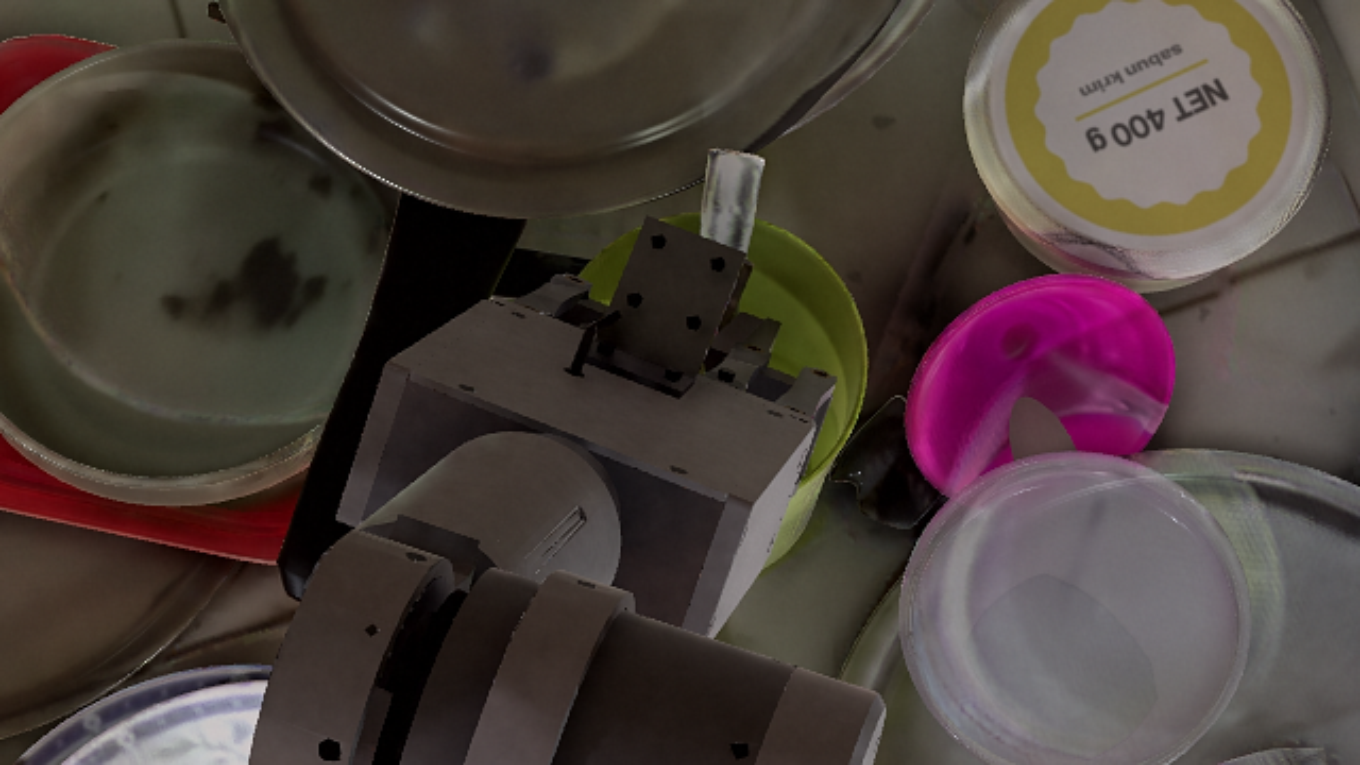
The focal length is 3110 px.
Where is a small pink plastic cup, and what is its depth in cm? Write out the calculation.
Position in the image: (1004, 358)
Opposite edges: (905, 407), (1172, 345)
Span in pixels = √((1172 - 905)² + (407 - 345)²) = 274 px
Actual span ≈ 8.9 cm
Depth = focal length · actual span / span in pixels = 3110 · 8.9 / 274 = 101.0 cm
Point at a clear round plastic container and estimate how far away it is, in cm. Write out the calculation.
Position in the image: (1108, 615)
Opposite edges: (899, 607), (1251, 607)
Span in pixels = 1251 - 899 = 352 px
Actual span ≈ 10.8 cm
Depth = focal length · actual span / span in pixels = 3110 · 10.8 / 352 = 95.4 cm
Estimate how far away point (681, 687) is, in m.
0.538
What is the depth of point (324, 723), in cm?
53.8
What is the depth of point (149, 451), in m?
0.997
